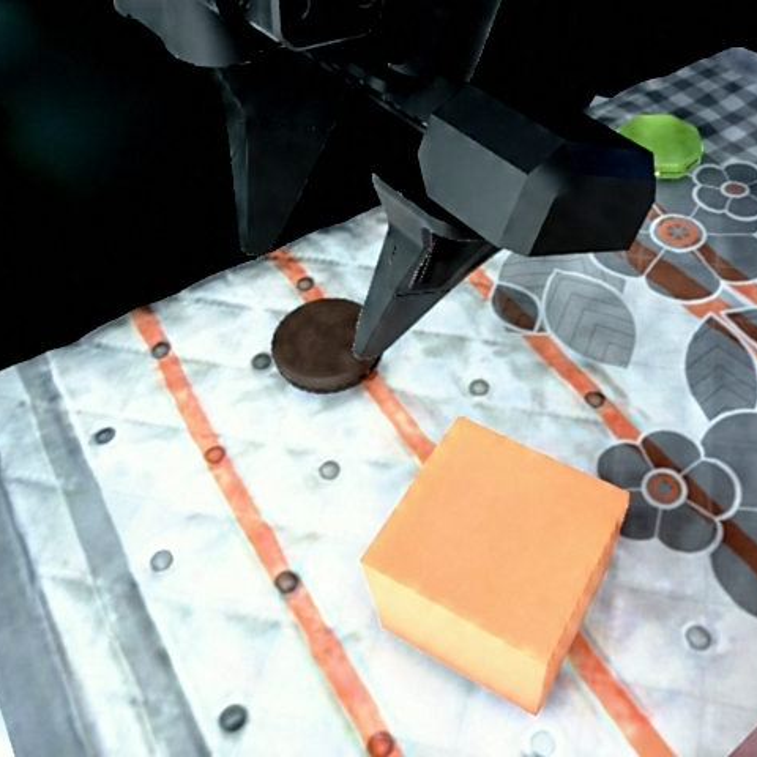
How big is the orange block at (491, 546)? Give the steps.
Real size ~ 7.5 cm
Endpoints: (437, 660), (537, 451)
Apparent size = sqrt((537 - 437)**2 + (660 - 451)**2) = 232 px
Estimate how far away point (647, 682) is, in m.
0.25
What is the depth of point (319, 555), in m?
0.27
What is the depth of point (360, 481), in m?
0.29
